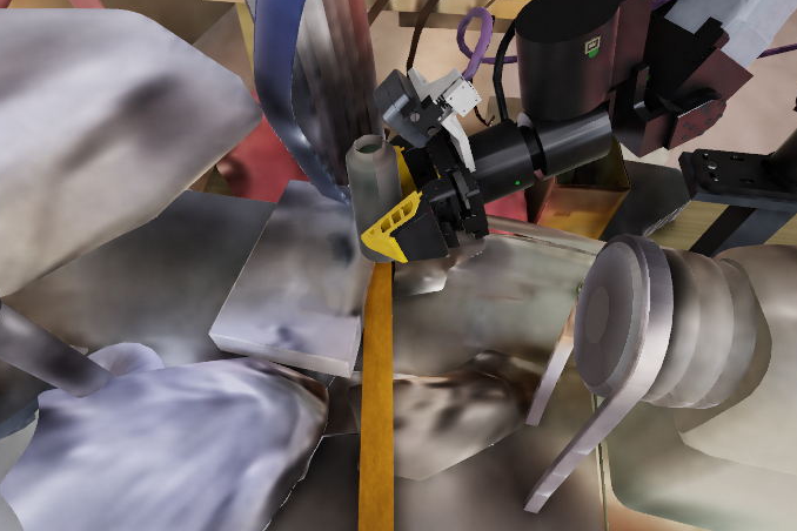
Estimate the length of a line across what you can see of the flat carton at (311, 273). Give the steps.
Physical span ≈ 12.8 cm
Edge pixels: (246, 259), (368, 286)
Span in pixels = √((368 − 246)² + (286 − 259)²) = 125 px
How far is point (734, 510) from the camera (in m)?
0.254
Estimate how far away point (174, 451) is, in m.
0.283
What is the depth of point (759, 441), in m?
0.178
